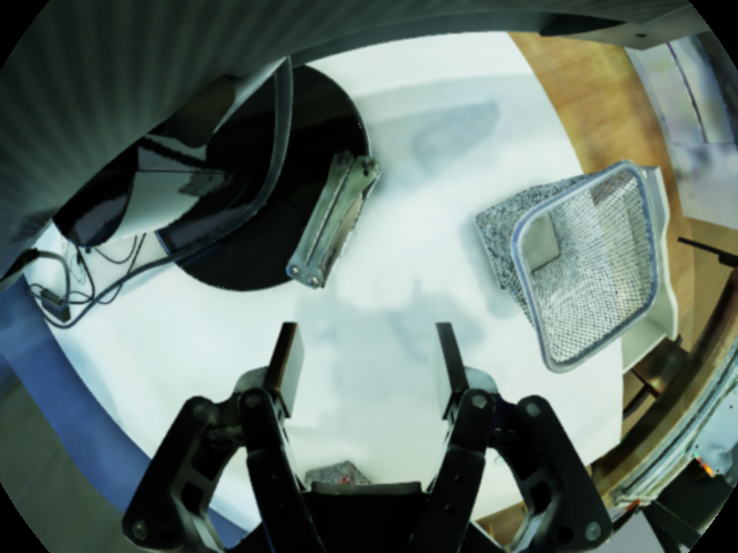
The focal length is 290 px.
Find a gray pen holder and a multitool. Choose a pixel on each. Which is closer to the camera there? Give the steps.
Gray pen holder: at (521, 219), depth ≈ 11.3 cm
Multitool: at (340, 198), depth ≈ 18.5 cm
Comparison: 11.3 < 18.5
Answer: gray pen holder
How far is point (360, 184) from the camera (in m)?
0.181
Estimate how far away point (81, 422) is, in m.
0.273
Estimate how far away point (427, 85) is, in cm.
18.8
